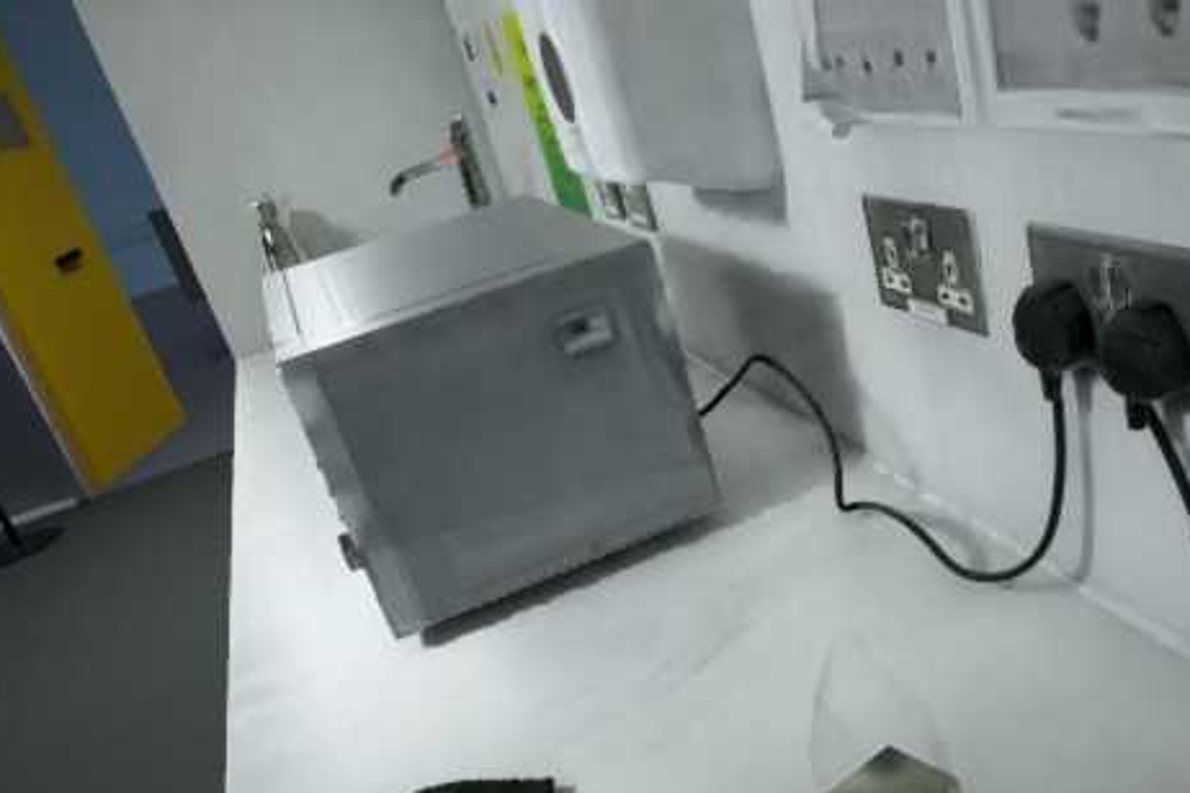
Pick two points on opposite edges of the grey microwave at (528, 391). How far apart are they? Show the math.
Real span ≈ 29.2 cm
Endpoints: (314, 463), (679, 341)
Span in the image = √((679 - 314)² + (463 - 341)²) = 385 px
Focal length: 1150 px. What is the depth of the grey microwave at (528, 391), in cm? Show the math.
Distance from the camera = focal length · real span / span in the image = 1150 · 29.2 / 385 = 87.2 cm
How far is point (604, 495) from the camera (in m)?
0.941
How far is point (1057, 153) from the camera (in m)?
0.624
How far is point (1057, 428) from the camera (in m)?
0.695
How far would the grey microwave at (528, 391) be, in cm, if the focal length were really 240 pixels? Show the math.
Distance from the camera = focal length · real span / span in the image = 240 · 29.2 / 385 = 18.2 cm
